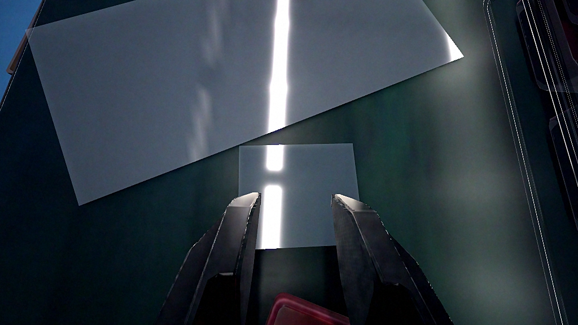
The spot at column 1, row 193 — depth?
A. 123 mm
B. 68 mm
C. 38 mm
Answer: A.
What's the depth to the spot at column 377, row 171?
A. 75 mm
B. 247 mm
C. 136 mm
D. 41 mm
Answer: C.
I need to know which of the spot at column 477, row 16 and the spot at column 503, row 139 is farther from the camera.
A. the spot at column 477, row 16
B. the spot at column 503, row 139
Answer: A.
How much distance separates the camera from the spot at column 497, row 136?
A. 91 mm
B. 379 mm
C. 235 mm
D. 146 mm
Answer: D.
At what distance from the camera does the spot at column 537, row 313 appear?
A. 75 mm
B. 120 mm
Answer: B.
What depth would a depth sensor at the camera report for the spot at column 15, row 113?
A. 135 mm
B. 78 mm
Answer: A.
